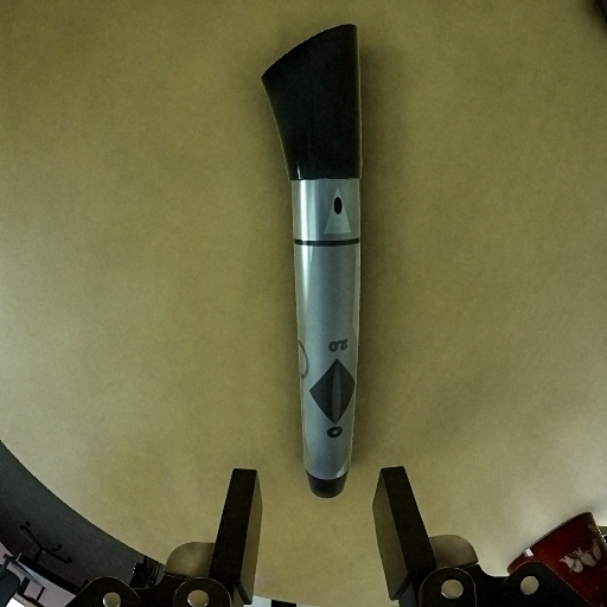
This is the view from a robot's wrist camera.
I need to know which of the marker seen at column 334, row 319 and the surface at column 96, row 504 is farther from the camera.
the surface at column 96, row 504
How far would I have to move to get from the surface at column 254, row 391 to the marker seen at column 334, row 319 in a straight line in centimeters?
approx. 4.1cm
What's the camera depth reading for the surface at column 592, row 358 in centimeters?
approx. 9.1cm
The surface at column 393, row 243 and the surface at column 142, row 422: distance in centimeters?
approx. 10.4cm
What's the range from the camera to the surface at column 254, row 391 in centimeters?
approx. 9.3cm
